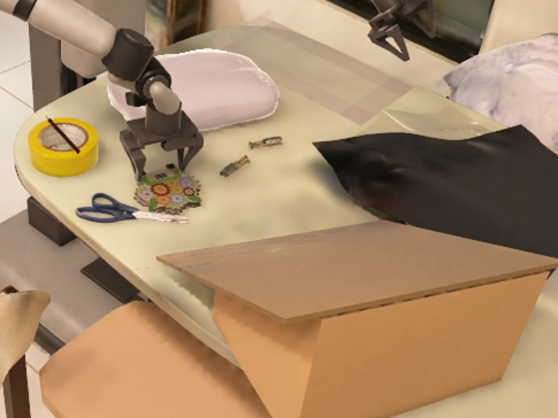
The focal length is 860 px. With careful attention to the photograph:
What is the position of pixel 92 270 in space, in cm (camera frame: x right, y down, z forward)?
(-44.4, 14.7, 204.8)

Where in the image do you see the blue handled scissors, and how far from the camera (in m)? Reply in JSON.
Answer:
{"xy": [119, 209], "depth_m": 1.393}

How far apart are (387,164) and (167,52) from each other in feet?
1.933

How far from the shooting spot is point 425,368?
111.0cm

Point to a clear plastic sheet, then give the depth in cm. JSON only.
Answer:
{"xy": [318, 74], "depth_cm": 179.4}

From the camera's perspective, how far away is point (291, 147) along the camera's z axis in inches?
62.69

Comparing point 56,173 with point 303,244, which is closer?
point 303,244

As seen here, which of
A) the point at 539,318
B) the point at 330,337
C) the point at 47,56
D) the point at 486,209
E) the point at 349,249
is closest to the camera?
the point at 330,337

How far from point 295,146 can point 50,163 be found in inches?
17.63

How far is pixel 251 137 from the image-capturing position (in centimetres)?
160.2

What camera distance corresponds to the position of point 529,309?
113.2cm

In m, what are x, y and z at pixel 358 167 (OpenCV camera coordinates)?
(0.136, -0.072, 1.480)

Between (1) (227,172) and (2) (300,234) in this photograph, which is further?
(1) (227,172)

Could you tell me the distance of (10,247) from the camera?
2.081m

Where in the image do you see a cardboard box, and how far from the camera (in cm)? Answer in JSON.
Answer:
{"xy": [426, 322], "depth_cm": 103.9}

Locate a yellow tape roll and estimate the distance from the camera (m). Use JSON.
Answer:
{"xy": [81, 133], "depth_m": 1.490}

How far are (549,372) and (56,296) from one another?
115.4 cm

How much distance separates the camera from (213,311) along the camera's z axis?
123.4 cm

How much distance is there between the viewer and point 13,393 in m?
1.493

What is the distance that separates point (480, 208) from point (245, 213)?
38.4 cm

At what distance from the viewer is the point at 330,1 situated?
2686 mm
